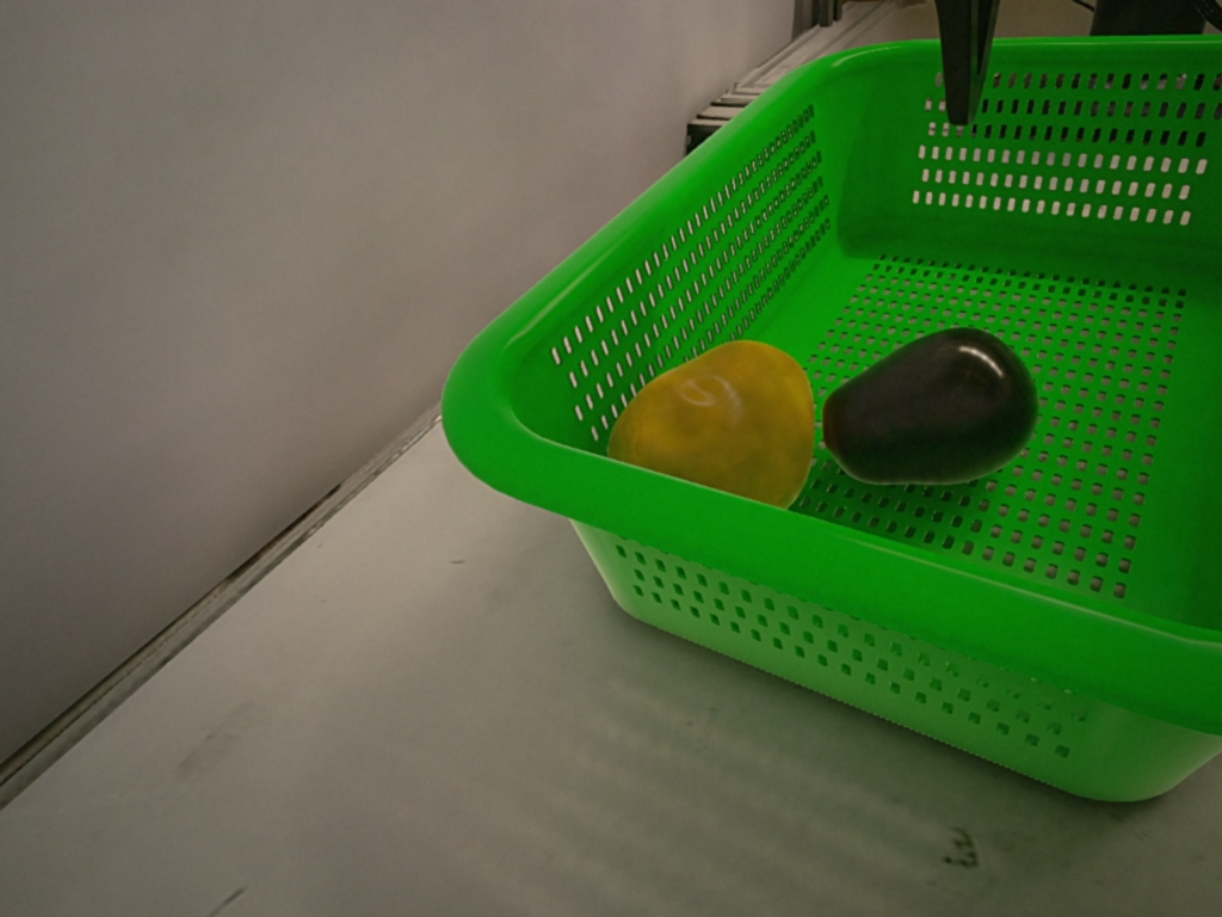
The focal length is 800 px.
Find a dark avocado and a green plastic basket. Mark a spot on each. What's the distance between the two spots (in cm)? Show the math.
Dark avocado: pixel (942, 387), depth ≈ 27.3 cm
Green plastic basket: pixel (1119, 733), depth ≈ 18.4 cm
Difference in the image plane ≈ 8.8 cm
Depth difference = 27.3 - 18.4 = 8.9 cm
Total distance = √(difference in the image plane² + depth difference²) = √(8.8² + 8.9²) = 12.5 cm
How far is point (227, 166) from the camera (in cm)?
34.0
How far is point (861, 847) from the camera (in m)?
0.22
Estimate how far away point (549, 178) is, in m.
0.53
